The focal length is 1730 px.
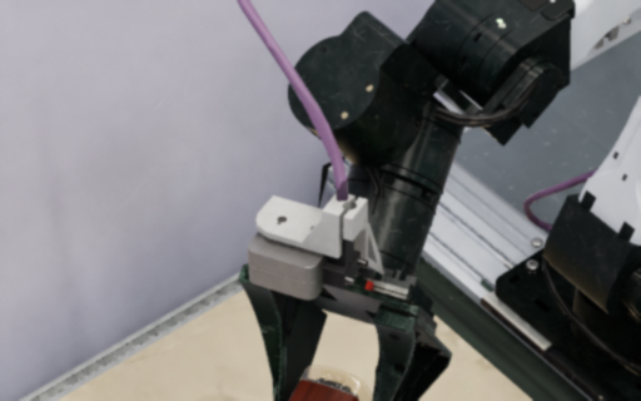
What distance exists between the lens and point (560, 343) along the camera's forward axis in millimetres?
1357

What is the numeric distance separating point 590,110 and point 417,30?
0.562m

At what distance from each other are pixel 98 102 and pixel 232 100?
138 mm

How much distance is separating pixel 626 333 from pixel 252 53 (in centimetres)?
36.4

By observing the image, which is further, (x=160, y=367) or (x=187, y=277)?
(x=187, y=277)

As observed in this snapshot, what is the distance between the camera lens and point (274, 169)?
58.19 inches

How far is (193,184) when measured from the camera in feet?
4.649

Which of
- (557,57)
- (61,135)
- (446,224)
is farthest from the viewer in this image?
(446,224)

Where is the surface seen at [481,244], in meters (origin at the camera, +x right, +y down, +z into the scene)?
(0.136, 0.037, 1.462)

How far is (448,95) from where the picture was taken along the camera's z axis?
98.4 cm

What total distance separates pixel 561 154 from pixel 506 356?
0.736ft

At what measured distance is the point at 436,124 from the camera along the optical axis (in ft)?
3.310

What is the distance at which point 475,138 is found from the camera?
1541 millimetres

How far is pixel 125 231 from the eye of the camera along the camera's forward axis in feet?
4.574

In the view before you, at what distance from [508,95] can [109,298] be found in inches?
21.19

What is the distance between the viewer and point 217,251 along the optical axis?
58.65 inches

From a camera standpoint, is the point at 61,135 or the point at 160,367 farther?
the point at 160,367

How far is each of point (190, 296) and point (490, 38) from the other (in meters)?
0.574

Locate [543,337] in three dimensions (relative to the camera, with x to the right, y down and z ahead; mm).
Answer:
(178, 109, 1380)

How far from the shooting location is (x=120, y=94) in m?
1.300

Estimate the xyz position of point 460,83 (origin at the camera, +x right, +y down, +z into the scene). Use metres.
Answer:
(0.082, -0.069, 1.016)

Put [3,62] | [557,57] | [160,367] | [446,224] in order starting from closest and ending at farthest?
[557,57] → [3,62] → [160,367] → [446,224]

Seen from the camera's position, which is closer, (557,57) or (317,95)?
(317,95)
